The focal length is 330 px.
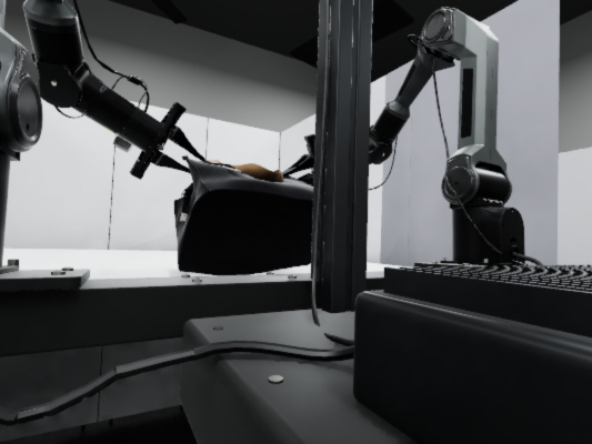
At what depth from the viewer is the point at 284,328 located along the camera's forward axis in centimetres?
24.5

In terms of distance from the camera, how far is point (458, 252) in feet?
1.692

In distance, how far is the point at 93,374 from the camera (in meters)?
1.396

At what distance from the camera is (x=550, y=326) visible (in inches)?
3.23

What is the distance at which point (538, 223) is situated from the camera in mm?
730

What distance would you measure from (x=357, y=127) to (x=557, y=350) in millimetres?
272

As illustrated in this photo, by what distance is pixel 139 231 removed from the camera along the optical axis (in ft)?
4.908

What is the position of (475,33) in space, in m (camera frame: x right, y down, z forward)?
(0.287, -0.301, 0.530)

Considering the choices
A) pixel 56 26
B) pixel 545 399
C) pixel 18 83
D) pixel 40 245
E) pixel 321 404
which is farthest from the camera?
pixel 40 245

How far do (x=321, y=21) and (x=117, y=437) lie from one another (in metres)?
1.638

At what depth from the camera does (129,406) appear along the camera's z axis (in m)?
1.456

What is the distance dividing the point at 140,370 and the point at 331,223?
19.2 centimetres

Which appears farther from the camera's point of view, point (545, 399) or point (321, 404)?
point (321, 404)

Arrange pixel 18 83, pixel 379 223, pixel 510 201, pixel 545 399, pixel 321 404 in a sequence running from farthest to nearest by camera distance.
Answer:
1. pixel 379 223
2. pixel 510 201
3. pixel 18 83
4. pixel 321 404
5. pixel 545 399

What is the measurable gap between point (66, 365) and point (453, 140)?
1637mm

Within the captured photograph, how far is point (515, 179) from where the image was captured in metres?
0.776

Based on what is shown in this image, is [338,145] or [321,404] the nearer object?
[321,404]

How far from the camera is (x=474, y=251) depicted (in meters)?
0.495

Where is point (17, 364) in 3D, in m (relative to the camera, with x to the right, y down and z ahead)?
(-1.055, 0.540, 1.276)

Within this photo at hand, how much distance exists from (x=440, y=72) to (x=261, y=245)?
793mm

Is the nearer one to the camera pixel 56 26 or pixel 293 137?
pixel 56 26

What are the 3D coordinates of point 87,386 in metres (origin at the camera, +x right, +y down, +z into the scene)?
(-0.095, 0.075, 0.153)

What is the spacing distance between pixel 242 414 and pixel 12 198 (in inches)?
61.67
